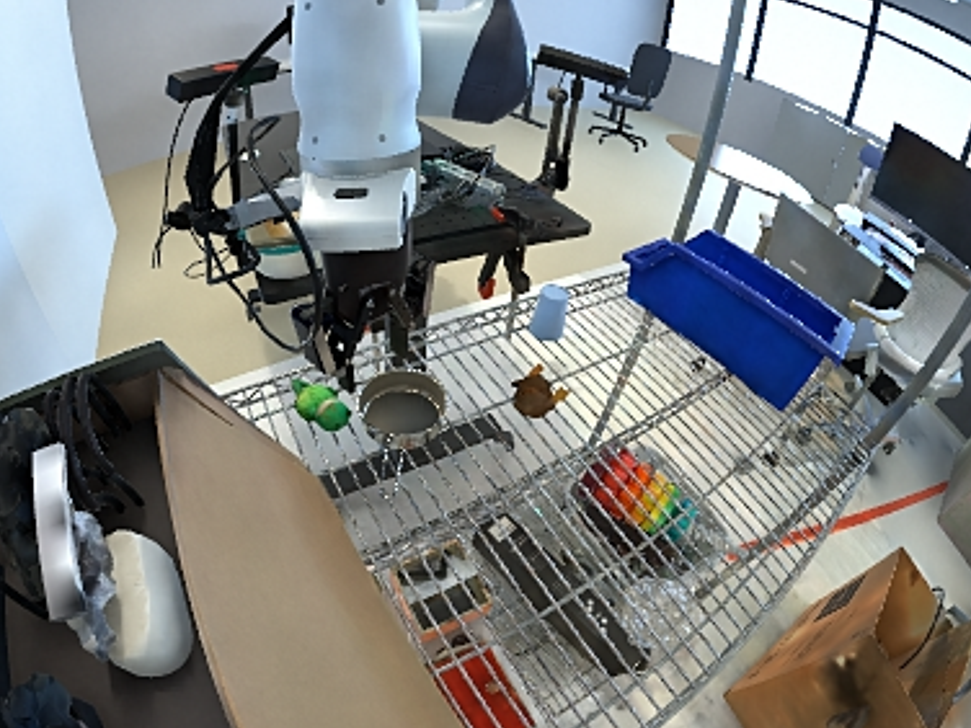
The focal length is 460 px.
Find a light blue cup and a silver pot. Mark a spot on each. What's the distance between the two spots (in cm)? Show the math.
Light blue cup: at (541, 329), depth ≈ 60.2 cm
Silver pot: at (393, 419), depth ≈ 50.3 cm
Offset across the image ≈ 21.5 cm
Depth offset = 60.2 - 50.3 = 9.9 cm
Straight-line distance = √(offset across the image² + depth offset²) = √(21.5² + 9.9²) = 23.7 cm
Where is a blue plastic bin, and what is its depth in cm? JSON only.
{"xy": [760, 344], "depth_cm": 51.8}
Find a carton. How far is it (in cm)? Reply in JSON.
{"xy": [830, 664], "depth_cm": 52.6}
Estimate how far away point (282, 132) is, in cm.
122.4
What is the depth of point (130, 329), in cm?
169.0
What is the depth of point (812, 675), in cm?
56.2
